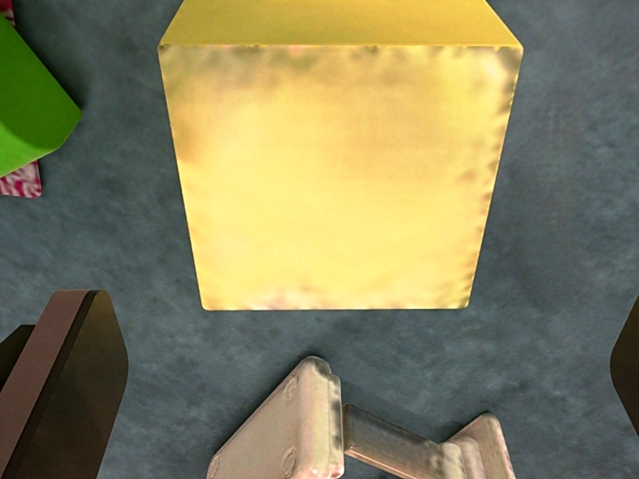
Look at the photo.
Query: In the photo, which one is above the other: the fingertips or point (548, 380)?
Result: In the photo, the fingertips are above point (548, 380).
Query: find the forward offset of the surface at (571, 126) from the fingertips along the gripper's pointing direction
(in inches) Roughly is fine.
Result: Estimated 4 inches.
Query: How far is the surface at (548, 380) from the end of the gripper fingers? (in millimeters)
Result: 221 millimeters in a straight line.
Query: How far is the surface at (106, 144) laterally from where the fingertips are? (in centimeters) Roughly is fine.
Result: 8 centimeters to the left, roughly.
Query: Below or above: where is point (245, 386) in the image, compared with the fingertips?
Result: In the image, point (245, 386) is below the fingertips.
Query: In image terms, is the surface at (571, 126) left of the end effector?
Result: Nope
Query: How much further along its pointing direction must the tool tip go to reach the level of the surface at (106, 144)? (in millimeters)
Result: I'd say 107 millimeters.
